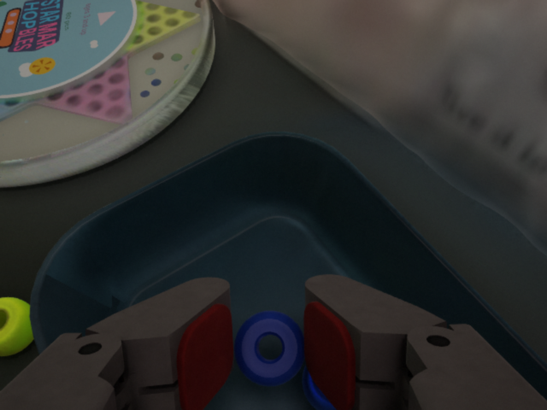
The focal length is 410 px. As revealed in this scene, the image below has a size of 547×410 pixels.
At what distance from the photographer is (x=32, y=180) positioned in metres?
0.26

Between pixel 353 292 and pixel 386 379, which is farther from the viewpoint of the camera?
pixel 353 292

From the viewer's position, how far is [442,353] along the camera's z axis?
4.11 inches

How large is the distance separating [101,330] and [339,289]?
80 mm

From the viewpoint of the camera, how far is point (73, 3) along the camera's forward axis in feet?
1.10

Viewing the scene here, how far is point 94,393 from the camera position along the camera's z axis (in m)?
0.09

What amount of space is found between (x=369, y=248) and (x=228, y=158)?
87mm

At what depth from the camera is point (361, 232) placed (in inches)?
8.37

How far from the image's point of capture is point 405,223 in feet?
0.61

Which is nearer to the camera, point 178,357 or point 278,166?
point 178,357

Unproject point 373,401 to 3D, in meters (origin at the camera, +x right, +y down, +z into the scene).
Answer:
(0.030, 0.059, 0.123)

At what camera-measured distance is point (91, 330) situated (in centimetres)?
12.4

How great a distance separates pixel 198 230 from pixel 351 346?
0.13 m

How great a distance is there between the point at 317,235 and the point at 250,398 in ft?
0.31

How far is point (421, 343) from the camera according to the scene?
0.357 feet

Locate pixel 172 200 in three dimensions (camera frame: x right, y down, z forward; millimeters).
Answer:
(-52, -2, 211)

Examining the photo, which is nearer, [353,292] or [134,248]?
[353,292]
